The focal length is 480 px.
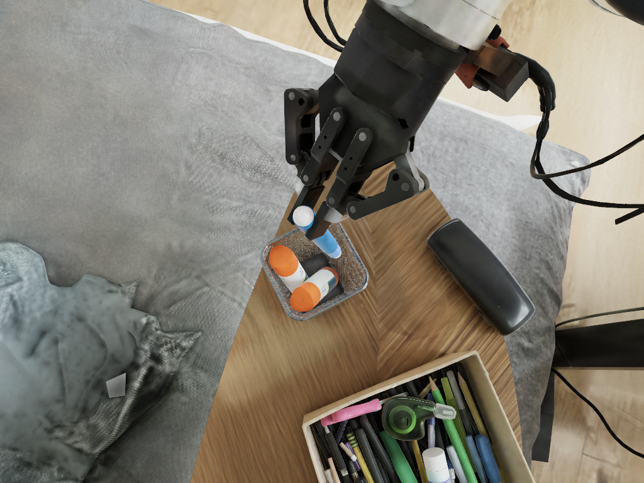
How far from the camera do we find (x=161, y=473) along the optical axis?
3.183 feet

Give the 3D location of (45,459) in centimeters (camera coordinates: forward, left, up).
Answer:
(92.6, 53.4, -42.1)

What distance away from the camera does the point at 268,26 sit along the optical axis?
5.830ft

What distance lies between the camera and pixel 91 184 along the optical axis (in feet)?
3.62

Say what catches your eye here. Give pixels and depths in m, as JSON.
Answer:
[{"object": "yellow pencil", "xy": [478, 424], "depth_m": 0.537}, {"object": "correction tape dispenser", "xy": [407, 424], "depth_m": 0.536}, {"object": "green pencil", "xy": [473, 480], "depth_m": 0.517}]

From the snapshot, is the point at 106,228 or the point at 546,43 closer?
the point at 106,228

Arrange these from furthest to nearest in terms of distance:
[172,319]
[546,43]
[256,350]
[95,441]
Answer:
1. [546,43]
2. [172,319]
3. [95,441]
4. [256,350]

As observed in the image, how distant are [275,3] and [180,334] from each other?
1.35 metres

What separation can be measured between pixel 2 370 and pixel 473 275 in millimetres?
906

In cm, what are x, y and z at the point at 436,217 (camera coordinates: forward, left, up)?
(65.9, -15.7, 3.3)

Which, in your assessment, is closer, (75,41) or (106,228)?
(106,228)

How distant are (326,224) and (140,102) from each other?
0.96m

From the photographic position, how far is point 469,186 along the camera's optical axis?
1169 mm

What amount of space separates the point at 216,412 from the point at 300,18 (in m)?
1.60

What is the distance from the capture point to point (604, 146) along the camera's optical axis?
1755 mm

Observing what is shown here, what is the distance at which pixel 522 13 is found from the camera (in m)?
1.88

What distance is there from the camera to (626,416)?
1.52m

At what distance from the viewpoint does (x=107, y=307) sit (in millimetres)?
1005
